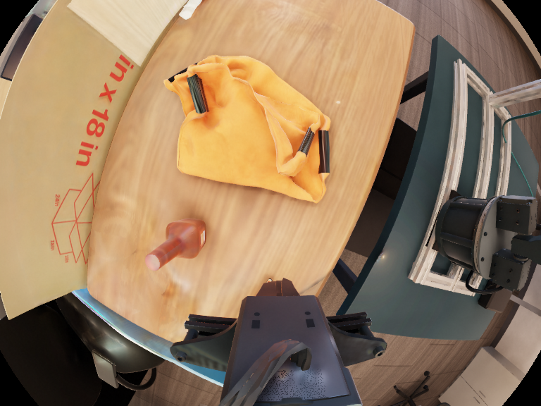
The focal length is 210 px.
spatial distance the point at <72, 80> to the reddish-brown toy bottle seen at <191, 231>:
215mm.
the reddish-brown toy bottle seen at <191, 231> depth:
191mm.
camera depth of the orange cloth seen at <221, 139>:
213mm.
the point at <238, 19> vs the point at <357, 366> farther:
The point at <357, 366>.
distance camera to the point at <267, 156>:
218mm.
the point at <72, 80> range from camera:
126mm.
